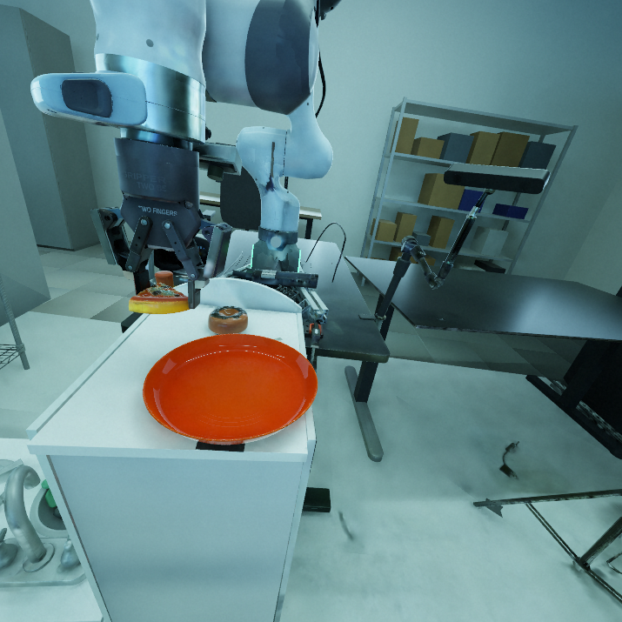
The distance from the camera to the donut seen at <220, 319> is 42.5 cm.
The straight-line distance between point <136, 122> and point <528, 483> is 172.2 cm.
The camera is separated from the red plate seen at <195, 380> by 32.8 cm.
